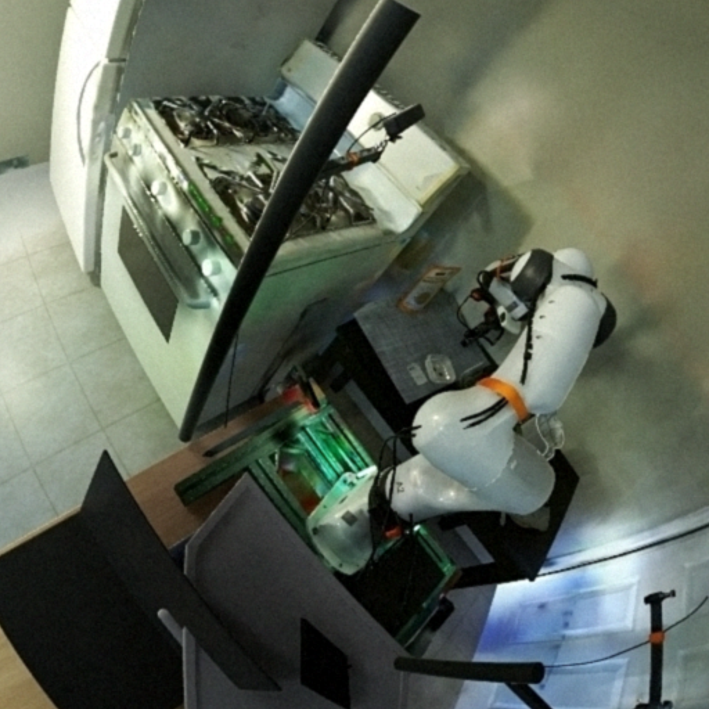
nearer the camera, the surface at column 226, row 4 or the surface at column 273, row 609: surface at column 273, row 609
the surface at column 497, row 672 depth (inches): 15.0
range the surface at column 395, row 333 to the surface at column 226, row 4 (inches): 45.2
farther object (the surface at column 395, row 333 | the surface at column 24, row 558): surface at column 395, row 333
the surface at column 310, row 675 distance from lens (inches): 18.3
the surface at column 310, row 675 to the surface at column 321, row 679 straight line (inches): 0.8
